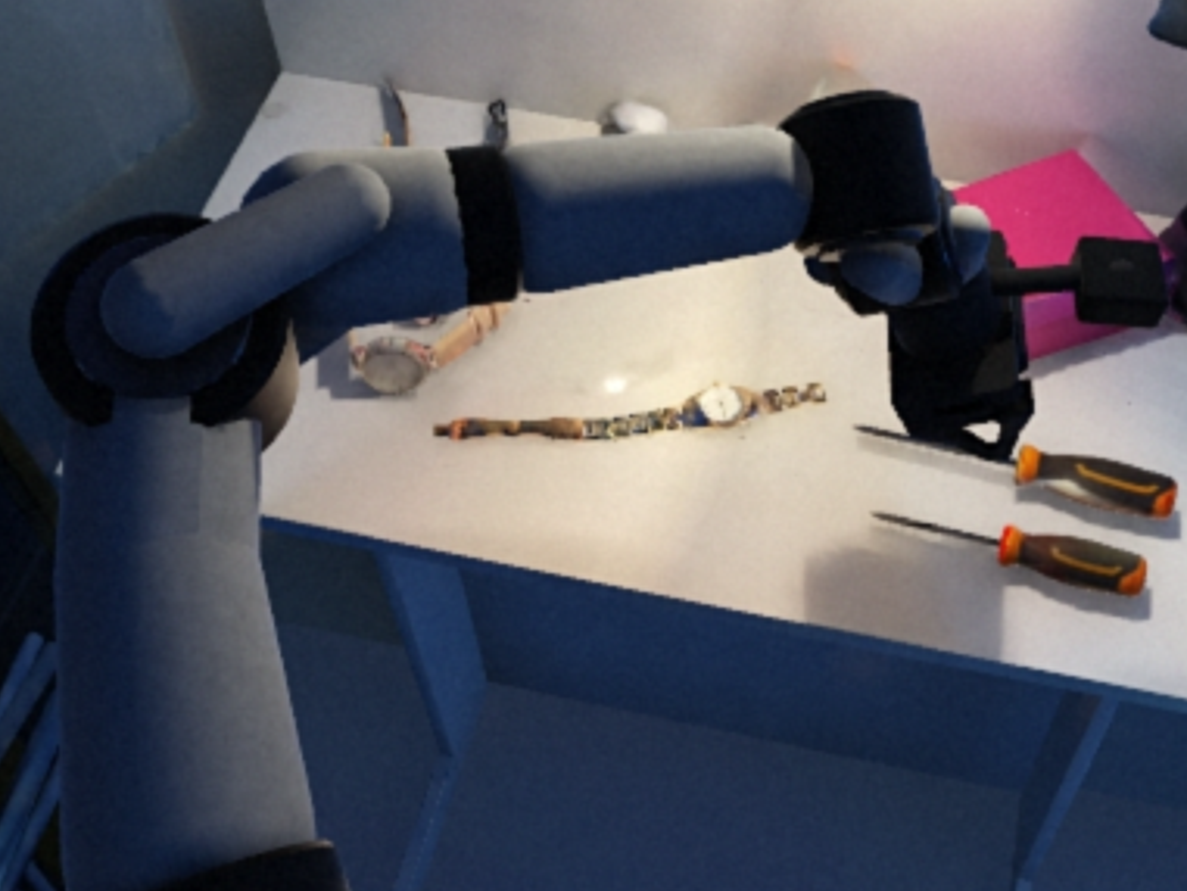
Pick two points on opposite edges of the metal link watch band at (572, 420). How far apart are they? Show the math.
Real size ≈ 25.3 cm
Edge pixels: (433, 434), (825, 396)
Apparent size = √((825 - 433)² + (434 - 396)²) = 394 px
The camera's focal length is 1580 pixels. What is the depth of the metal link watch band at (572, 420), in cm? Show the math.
Distance from the camera = focal length · real size / apparent size = 1580 · 25.3 / 394 = 101.5 cm
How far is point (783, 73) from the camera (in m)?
1.105
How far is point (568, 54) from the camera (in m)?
1.135
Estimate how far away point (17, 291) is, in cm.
160.4
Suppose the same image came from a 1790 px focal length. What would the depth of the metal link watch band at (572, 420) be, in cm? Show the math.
Distance from the camera = focal length · real size / apparent size = 1790 · 25.3 / 394 = 114.9 cm
